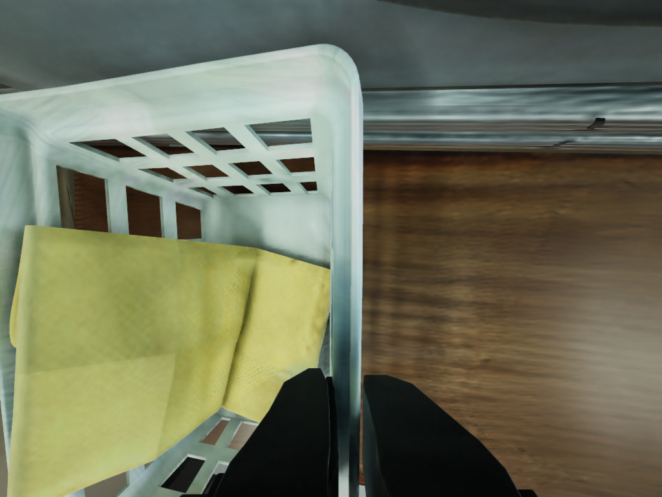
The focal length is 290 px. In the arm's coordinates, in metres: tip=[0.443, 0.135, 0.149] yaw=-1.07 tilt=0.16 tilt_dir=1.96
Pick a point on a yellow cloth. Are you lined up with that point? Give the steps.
Yellow cloth: at (160, 305)
Going straight down, the gripper lands at: (361, 319)
Error right in the picture ≈ -0.058 m
Error up in the picture ≈ 0.024 m
Picture right, in the arm's axes = (cos(yaw), sin(yaw)) = (cos(-1.07), sin(-1.07)) = (0.480, -0.877)
Picture up, in the arm's axes = (-sin(yaw), cos(yaw)) = (0.877, 0.480)
Move = error right × picture right + error up × picture up = -0.058 × (0.480, -0.877) + 0.024 × (0.877, 0.480) = (-0.007, 0.062) m
Target = tip + move = (0.443, 0.135) + (-0.007, 0.062) = (0.436, 0.197) m
Distance to move = √((-0.007)² + 0.062²) = 0.062 m
Lined up (within 0.02 m)? 0.062 ≥ 0.02, so no
